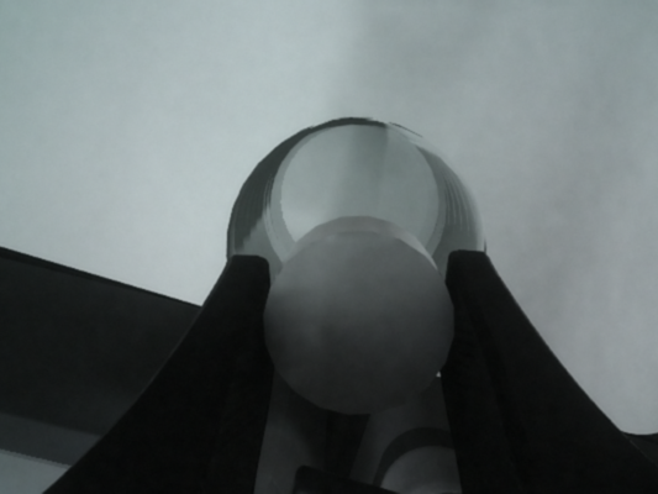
Guess how far the surface at column 583, row 225 is from the lens. No need to be exact.
37 cm
between the bottle near column 342, row 308 and the surface at column 649, row 147 which is further from camera
the surface at column 649, row 147
Straight-line distance, the surface at column 649, row 147 to the bottle near column 342, row 308? No need to be exact.
31 cm
At what distance from the camera does the surface at column 264, row 488 appear? No need to be exact.
62 cm
Estimate the camera's range to the surface at column 416, row 17. No need to be exact.
35 cm
Judging from the image, how far is the surface at column 68, row 167 from the surface at column 583, row 225? No need to be exact.
27 cm
Could you estimate how far the surface at column 211, row 99 is from the camera? No need to be exact.
36 cm
